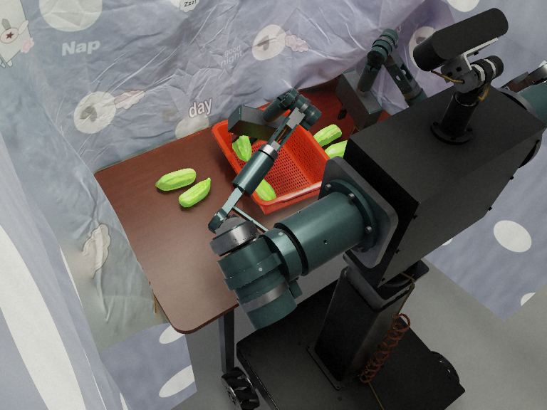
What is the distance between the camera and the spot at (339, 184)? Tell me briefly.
The spot at (339, 184) sits about 30 inches away.

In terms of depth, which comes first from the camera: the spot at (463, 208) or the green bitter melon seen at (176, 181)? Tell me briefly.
Closer: the spot at (463, 208)

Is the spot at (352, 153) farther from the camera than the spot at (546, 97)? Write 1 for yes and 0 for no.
0

